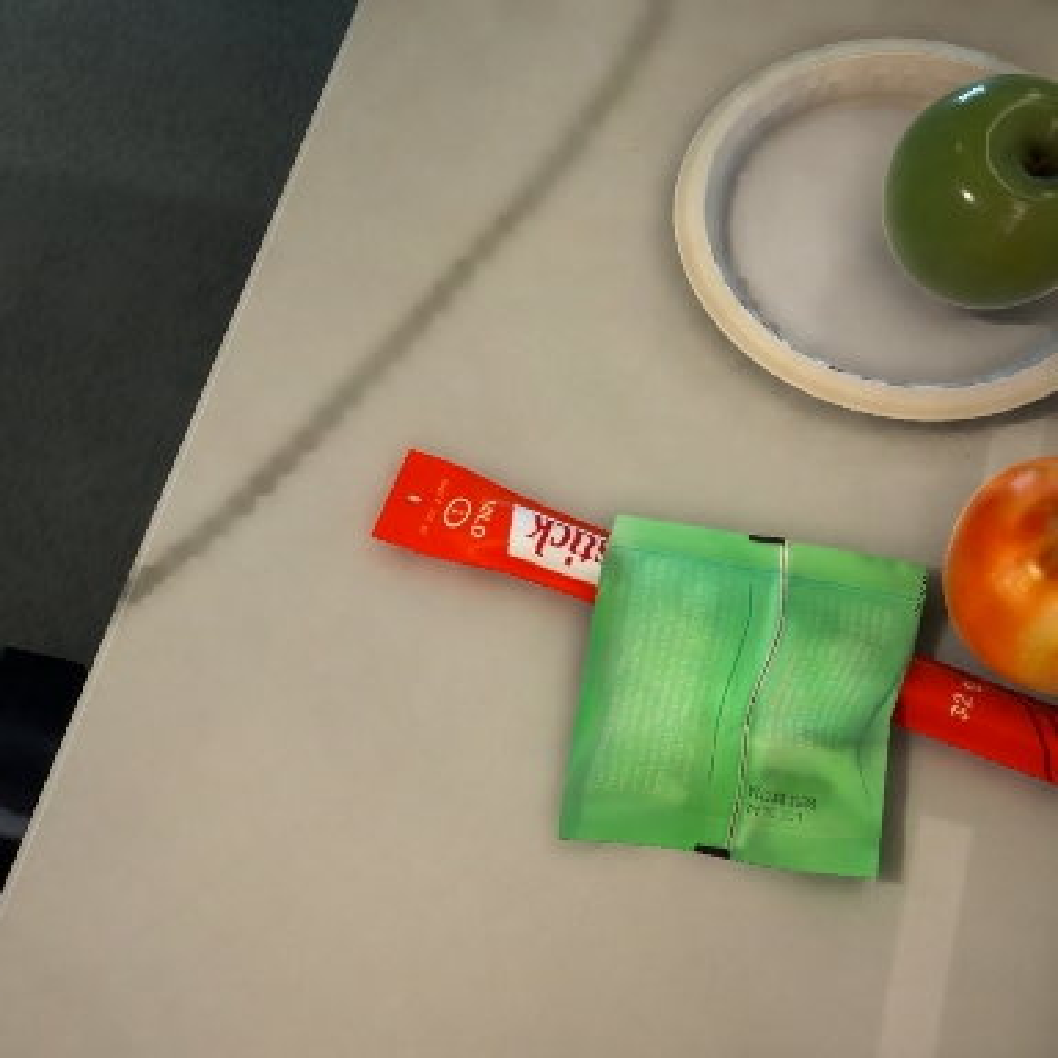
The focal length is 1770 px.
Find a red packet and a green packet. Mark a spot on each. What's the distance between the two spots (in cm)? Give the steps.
Red packet: pixel (425, 519), depth ≈ 55.8 cm
Green packet: pixel (748, 725), depth ≈ 51.0 cm
Gap in the image plane ≈ 10.9 cm
Depth gap = 55.8 − 51.0 = 4.8 cm
Total distance = √(gap in the image plane² + depth gap²) = √(10.9² + 4.8²) = 11.9 cm
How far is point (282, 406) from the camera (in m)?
0.59
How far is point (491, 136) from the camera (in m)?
0.63
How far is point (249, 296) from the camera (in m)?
0.61
